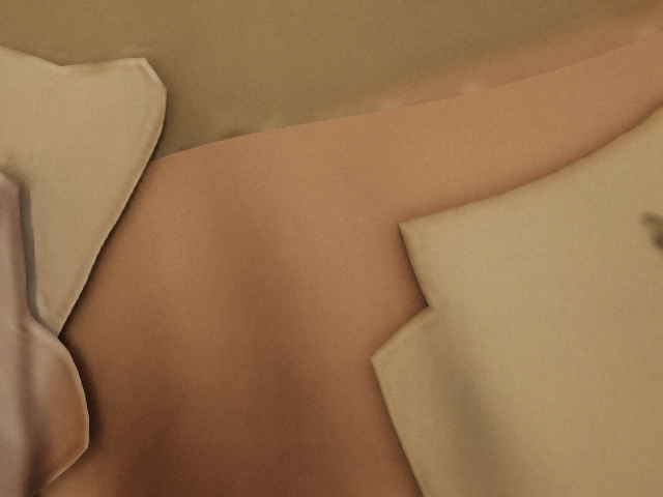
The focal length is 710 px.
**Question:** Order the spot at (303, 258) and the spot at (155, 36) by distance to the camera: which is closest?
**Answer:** The closer one is the spot at (303, 258).

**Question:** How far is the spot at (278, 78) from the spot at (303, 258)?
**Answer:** It comes to 103 millimeters.

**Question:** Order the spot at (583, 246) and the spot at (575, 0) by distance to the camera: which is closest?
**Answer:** The spot at (583, 246) is closest.

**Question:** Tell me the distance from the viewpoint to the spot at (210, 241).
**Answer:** About 329 millimeters.

